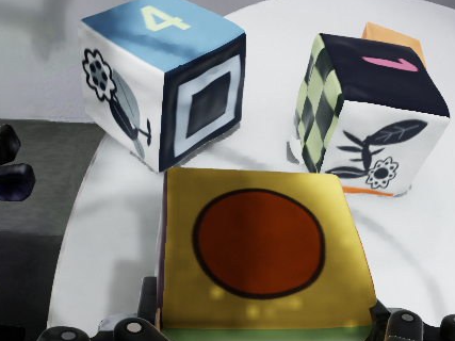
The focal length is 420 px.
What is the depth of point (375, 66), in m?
0.230
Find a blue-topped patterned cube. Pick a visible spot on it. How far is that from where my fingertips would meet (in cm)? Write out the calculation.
Where the fingertips would meet: at (247, 288), depth: about 17.1 cm
Blue-topped patterned cube: at (171, 91), depth: about 22.2 cm
Ahead = object depth - fingertip depth = 22.2 - 17.1 = 5.1 cm
Right of the fingertips: about -3.3 cm
Down from the fingertips: about -9.5 cm
Distance = sqrt(ahead^2 + right^2 + down^2) = sqrt(5.1^2 + (-3.3)^2 + (-9.5)^2) = 11.3 cm
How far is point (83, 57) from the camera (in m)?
0.253
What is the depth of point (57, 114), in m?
1.330
